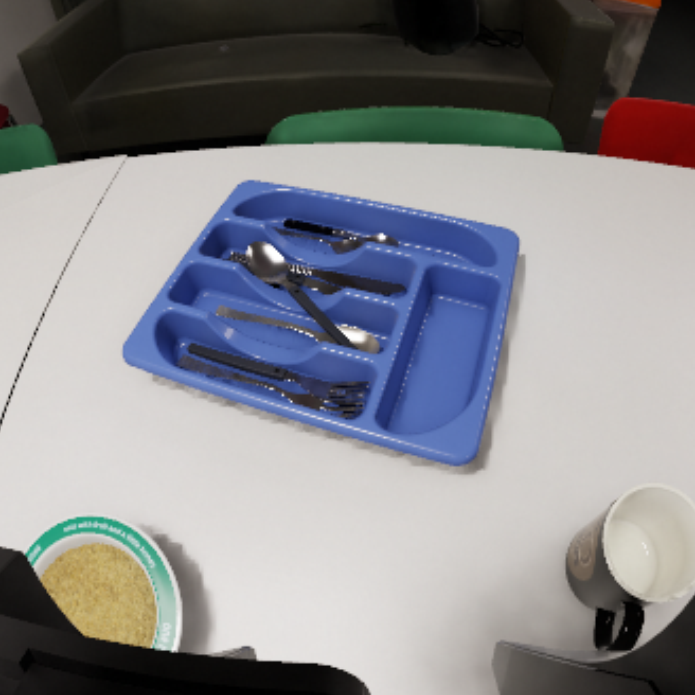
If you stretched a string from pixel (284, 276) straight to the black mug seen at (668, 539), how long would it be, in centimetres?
about 45.6 cm

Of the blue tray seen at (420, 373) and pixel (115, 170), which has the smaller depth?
the blue tray seen at (420, 373)

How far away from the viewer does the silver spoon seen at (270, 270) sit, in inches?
about 22.0 in

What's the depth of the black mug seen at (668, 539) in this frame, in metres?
about 0.340 m

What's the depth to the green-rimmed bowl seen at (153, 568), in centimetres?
about 35.0 cm

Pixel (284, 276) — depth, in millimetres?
about 549 mm

